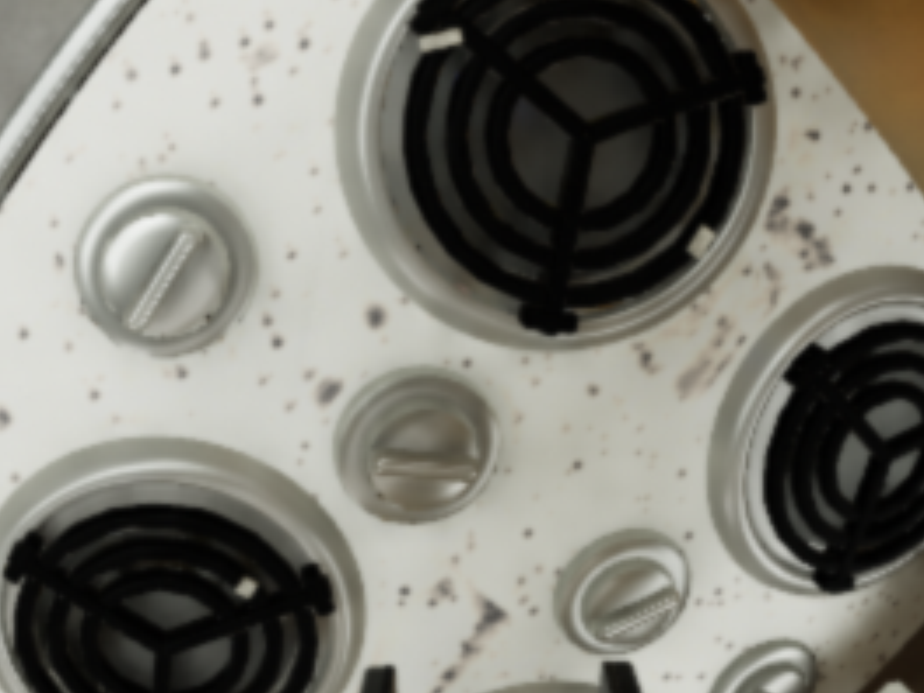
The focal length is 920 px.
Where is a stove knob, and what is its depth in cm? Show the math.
Location: (439, 421)
Opposite edges: (357, 505), (477, 385)
Span in the image = sqrt((477 - 357)^2 + (505 - 385)^2) = 170 px
Real span ≈ 5.2 cm
Depth = focal length * real span / span in the image = 920 * 5.2 / 170 = 28.1 cm
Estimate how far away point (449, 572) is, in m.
0.306
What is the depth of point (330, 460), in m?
0.279
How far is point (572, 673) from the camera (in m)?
0.338
